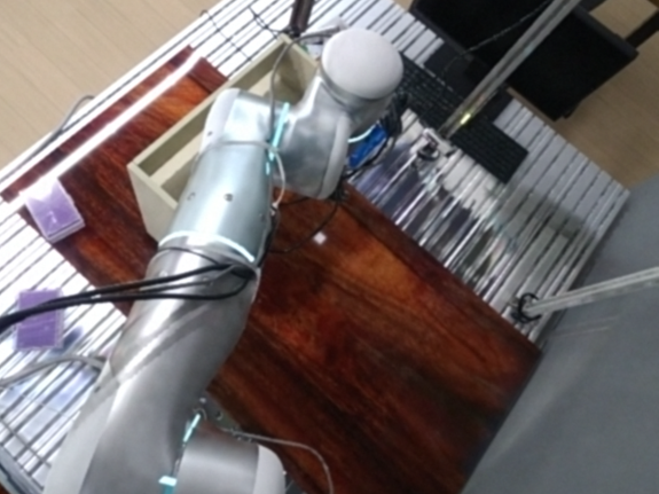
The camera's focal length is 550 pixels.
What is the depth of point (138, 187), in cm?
99.2
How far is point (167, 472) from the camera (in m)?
0.383
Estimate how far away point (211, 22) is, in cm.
151.7
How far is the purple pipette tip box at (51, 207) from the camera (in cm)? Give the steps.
Real size: about 13.4 cm
Endpoints: (37, 182), (67, 234)
Size in the image = sqrt((67 - 37)^2 + (234 - 182)^2) = 60 px
Depth = focal length * real size / size in the image = 550 * 13.4 / 60 = 122.8 cm
